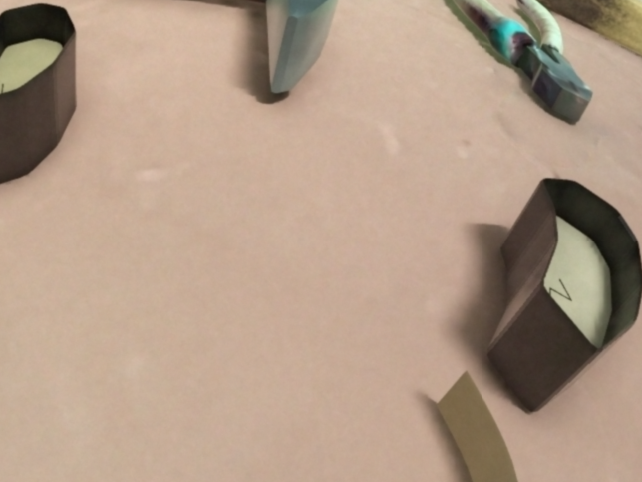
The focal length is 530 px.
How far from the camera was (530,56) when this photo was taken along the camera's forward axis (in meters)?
0.23

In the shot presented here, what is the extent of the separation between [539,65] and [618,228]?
13.0cm

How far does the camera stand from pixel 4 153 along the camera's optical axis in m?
0.10

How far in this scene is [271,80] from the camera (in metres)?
0.15

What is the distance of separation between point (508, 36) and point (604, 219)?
144 millimetres

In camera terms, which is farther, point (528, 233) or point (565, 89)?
point (565, 89)

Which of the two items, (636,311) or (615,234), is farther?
(615,234)

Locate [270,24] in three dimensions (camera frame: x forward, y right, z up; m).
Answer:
(0.175, -0.018, 0.076)

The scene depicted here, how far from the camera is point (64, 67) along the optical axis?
0.12 meters

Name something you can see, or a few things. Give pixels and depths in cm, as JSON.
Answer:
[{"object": "pliers", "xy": [544, 70], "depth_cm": 21.1}, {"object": "dark brown ring", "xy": [549, 356], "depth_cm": 9.3}]

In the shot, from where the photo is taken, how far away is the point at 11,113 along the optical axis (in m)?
0.10

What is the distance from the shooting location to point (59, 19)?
0.422 ft

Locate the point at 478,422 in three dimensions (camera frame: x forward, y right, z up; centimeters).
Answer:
(8.7, 2.7, -3.2)

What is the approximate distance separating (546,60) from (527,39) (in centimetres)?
1.4

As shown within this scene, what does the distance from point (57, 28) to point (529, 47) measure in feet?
0.68

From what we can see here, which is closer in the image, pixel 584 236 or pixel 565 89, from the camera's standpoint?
pixel 584 236

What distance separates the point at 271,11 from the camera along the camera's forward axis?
0.584ft

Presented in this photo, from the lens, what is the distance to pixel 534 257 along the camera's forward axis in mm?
114
